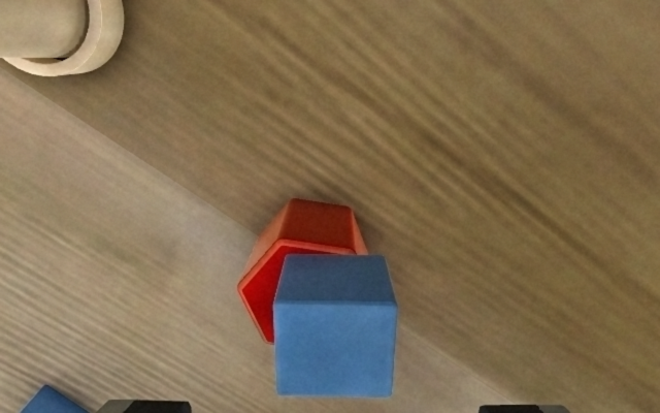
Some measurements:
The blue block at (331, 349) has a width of 0.029 m.
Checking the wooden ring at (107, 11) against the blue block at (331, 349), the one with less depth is the blue block.
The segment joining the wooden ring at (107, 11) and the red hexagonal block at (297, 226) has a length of 0.087 m.
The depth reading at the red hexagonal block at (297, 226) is 0.137 m.
